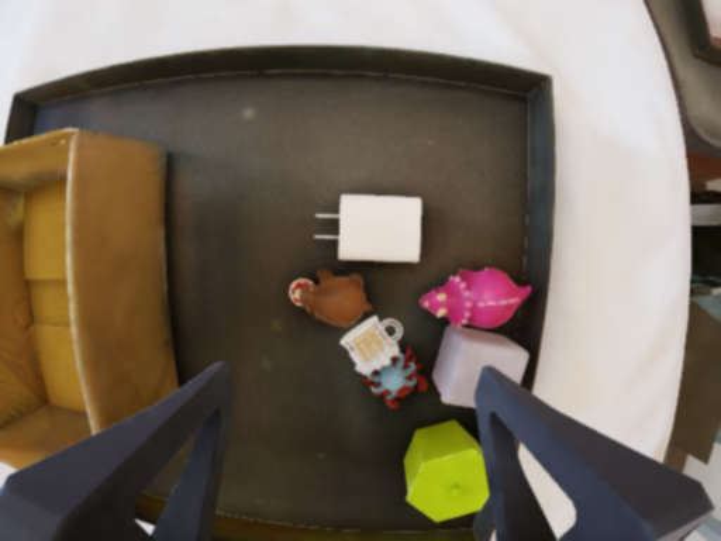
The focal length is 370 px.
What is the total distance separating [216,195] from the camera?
211 millimetres

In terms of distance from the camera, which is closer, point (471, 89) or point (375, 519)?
point (471, 89)

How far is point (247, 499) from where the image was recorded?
22.8cm

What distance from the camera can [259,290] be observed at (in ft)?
0.71

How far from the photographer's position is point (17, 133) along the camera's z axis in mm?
186

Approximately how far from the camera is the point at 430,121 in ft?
0.68

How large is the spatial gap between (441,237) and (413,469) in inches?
5.54

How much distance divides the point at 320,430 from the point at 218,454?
141 millimetres

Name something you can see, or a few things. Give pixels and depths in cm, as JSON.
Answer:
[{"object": "white power adapter", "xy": [358, 226], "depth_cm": 19.5}, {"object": "green faceted block", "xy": [440, 440], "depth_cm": 20.1}]

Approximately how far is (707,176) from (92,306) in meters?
0.79

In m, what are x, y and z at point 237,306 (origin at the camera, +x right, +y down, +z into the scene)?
(-0.076, 0.022, 0.216)

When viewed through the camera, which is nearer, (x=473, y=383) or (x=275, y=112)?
(x=473, y=383)

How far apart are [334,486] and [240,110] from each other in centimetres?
25.9

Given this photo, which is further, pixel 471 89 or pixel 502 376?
pixel 471 89

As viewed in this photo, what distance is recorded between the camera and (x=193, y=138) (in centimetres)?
20.8

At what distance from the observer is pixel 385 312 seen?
216mm

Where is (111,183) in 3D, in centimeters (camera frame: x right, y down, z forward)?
(-12.4, -4.3, 15.0)

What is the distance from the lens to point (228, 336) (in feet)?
0.71
